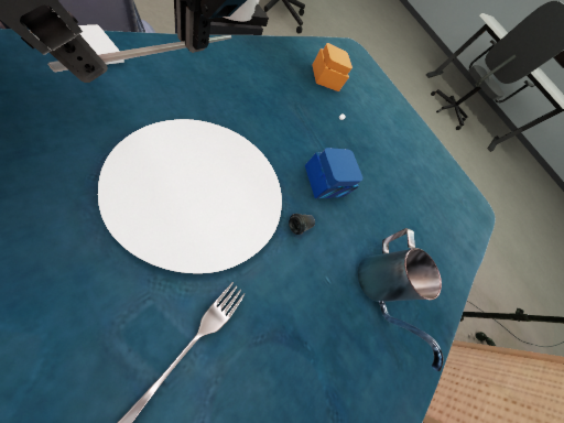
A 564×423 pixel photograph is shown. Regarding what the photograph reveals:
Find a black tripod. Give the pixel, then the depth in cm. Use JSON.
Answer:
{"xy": [491, 315], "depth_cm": 80.1}

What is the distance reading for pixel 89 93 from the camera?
25.9 centimetres

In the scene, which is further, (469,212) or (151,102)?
(469,212)

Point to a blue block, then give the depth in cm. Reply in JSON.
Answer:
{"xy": [332, 177], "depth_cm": 30.4}

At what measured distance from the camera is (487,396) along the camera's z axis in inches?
31.34

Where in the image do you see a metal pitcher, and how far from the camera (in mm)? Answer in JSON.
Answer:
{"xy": [377, 273], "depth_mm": 285}

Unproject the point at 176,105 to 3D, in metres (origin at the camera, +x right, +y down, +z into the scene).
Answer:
(-0.156, -0.158, 0.303)

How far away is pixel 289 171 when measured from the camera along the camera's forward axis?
0.342 meters

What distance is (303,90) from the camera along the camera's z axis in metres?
0.442

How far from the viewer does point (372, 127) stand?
500 mm

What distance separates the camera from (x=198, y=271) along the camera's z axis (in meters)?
0.216

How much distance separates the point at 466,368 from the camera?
0.942 m

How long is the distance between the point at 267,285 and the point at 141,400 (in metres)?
0.148

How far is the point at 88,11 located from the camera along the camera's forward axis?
1.246 ft

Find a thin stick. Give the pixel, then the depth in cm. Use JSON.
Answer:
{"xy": [116, 55], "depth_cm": 17.2}

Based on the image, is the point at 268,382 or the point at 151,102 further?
the point at 151,102

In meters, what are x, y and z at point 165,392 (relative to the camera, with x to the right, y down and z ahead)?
(-0.106, 0.166, 0.186)

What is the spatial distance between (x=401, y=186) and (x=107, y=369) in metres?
0.538

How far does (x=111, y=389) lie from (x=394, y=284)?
0.309 metres

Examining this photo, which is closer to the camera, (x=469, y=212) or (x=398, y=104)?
(x=469, y=212)

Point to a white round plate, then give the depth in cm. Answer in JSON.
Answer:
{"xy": [183, 187], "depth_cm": 26.0}

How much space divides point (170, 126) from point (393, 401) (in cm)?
46.6

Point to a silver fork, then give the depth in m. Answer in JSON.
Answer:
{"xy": [209, 318], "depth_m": 0.209}
